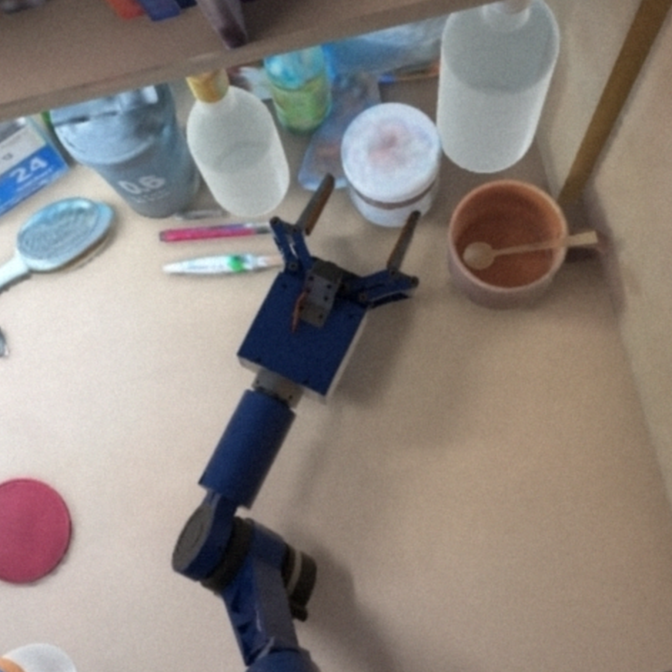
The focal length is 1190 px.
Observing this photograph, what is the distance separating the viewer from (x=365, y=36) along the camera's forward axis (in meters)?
1.006

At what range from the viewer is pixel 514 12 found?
816 millimetres

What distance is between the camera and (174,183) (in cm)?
102.5

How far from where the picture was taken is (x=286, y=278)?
99.6 cm

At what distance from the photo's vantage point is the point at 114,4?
1.981ft

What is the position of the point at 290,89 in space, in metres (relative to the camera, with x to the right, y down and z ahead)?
(-0.038, -0.206, 0.982)

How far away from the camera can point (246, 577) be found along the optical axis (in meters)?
0.928

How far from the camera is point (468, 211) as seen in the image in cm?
101.9

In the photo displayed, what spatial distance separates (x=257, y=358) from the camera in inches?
38.49

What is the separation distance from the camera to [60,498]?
1051 mm
